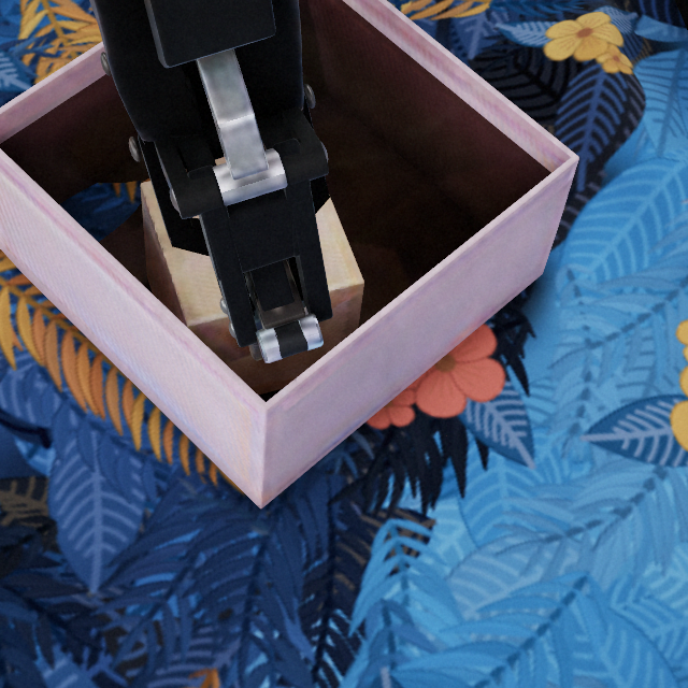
Is the spot at pixel (331, 601) nearer to the camera than the spot at pixel (392, 125), or the other way round?
=> the spot at pixel (331, 601)
From where this photo was taken, how far away is the spot at pixel (174, 468)? (in cm)
=> about 56.5 centimetres
I'd like the distance from the camera to the spot at pixel (110, 518). (in cm)
=> about 55.3 centimetres
Give me the range from the camera to the spot at pixel (151, 588). (in cm)
=> about 53.7 centimetres
depth from camera for the spot at pixel (130, 462)
(in cm)
=> about 56.5 centimetres
I'd like to know the distance between the spot at pixel (392, 125) and the spot at pixel (174, 468). (in cm)
=> about 16.1 centimetres
